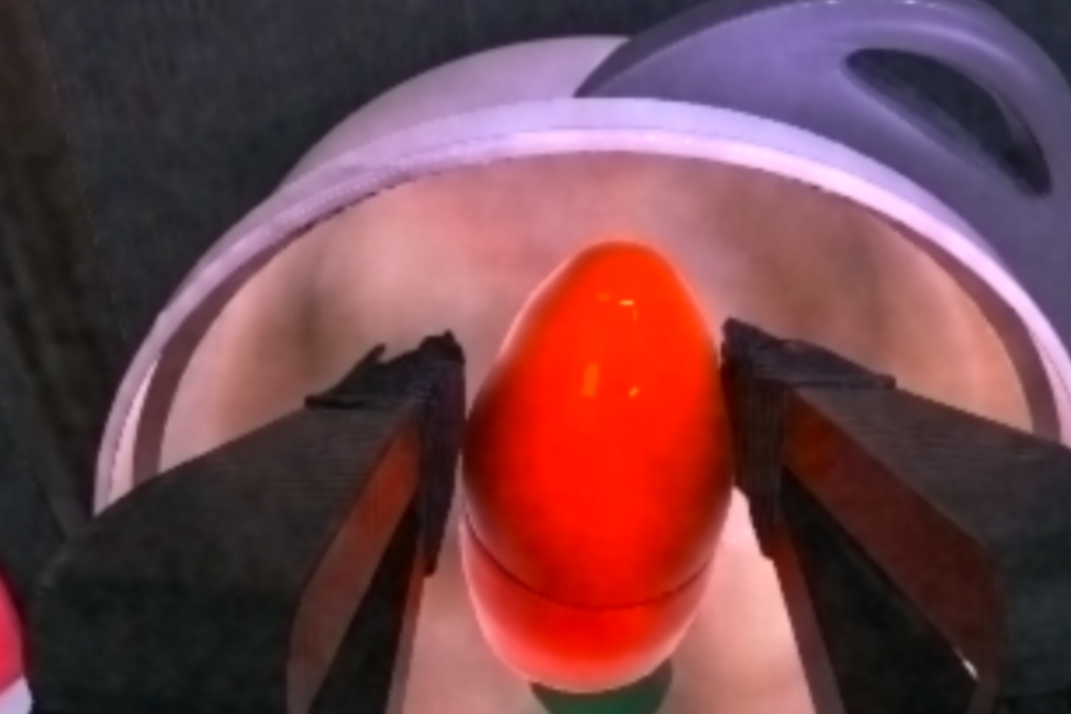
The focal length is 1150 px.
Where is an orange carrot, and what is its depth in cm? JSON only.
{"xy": [600, 645], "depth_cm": 13.8}
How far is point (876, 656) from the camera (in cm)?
10.9
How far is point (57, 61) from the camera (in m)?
0.156
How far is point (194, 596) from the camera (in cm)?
7.2
